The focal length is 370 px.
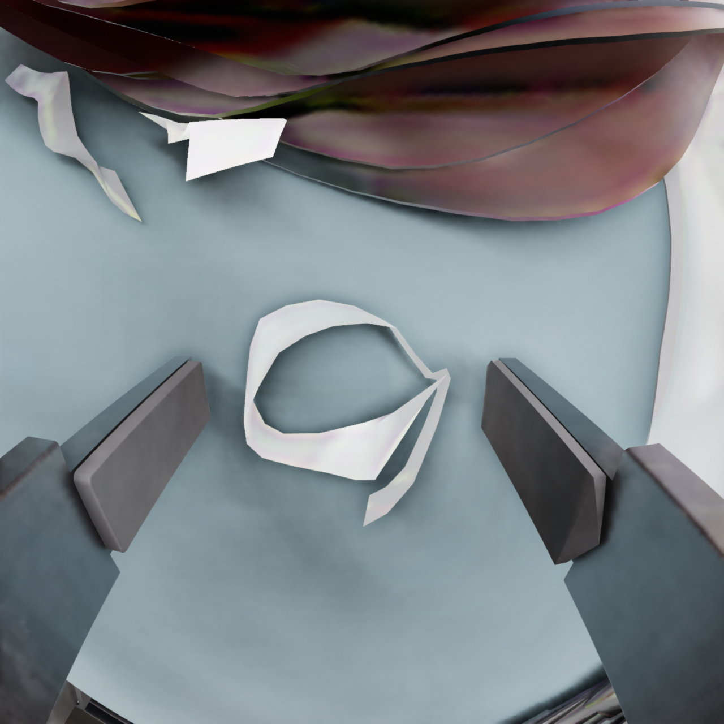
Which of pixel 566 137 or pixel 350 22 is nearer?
pixel 350 22

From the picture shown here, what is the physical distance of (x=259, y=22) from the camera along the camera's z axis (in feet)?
0.14

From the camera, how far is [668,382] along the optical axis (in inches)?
3.45

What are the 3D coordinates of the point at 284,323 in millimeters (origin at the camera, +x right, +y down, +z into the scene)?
(-17, -8, 79)

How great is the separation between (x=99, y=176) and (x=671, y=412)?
183 millimetres

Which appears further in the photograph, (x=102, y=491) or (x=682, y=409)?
(x=682, y=409)

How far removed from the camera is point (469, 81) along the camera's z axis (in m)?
0.07

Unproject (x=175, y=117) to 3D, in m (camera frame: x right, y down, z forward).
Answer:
(-0.049, -0.064, 0.074)

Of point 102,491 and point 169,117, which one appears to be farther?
point 169,117

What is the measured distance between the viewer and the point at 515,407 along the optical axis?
0.202ft

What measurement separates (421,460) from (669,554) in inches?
2.11

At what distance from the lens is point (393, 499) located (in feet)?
0.24

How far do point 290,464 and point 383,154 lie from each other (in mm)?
73

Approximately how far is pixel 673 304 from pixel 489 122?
77mm

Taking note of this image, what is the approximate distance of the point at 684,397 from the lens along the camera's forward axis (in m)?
0.09

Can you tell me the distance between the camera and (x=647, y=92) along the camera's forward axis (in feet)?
0.21

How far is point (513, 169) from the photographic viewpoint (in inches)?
2.74

